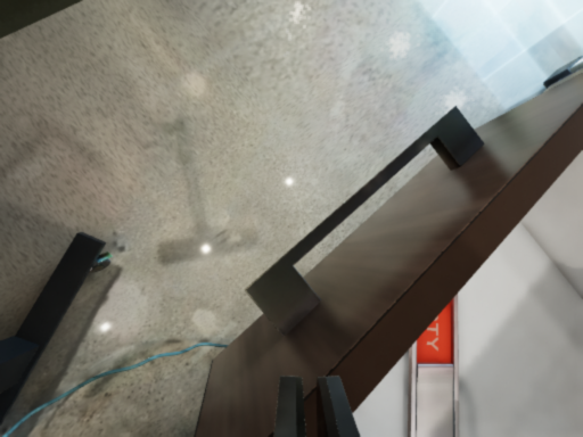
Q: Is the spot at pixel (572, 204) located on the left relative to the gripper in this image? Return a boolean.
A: false
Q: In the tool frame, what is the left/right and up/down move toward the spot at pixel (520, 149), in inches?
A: 5.2 to the right / 4.1 up
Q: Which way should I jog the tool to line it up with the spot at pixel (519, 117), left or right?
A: right
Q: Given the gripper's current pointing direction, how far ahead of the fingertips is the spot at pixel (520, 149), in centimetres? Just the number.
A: 7.0
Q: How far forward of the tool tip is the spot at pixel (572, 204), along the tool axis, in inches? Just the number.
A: 5.5
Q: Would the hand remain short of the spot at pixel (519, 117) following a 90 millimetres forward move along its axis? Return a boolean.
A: true
